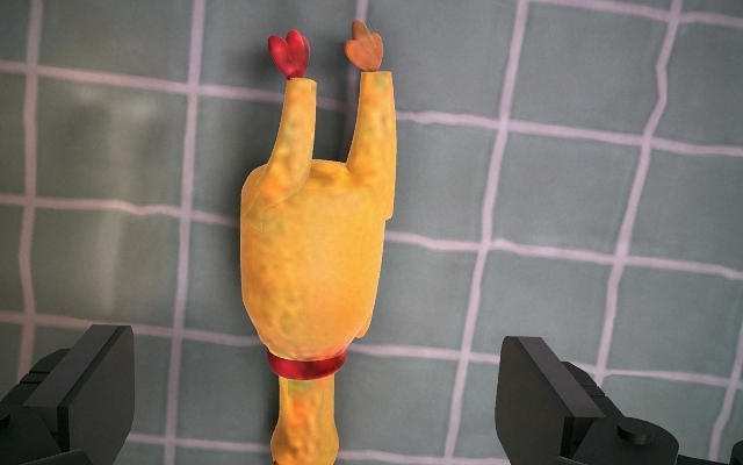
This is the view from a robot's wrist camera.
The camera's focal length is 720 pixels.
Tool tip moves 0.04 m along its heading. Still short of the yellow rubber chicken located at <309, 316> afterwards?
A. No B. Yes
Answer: B
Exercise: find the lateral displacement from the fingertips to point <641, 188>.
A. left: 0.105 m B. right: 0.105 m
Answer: B
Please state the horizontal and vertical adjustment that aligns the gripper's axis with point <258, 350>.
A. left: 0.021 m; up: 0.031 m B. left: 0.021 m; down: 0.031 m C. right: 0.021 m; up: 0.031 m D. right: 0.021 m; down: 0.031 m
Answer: B
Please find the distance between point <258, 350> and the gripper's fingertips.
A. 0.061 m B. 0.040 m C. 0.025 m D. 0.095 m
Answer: D
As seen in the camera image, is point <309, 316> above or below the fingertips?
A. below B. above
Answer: B
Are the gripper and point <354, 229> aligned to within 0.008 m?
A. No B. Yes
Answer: A
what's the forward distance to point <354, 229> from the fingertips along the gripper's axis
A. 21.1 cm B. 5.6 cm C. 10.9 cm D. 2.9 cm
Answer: B
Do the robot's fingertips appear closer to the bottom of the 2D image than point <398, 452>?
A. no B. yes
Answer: A
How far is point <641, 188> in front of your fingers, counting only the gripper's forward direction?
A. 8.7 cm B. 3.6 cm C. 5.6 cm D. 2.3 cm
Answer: A
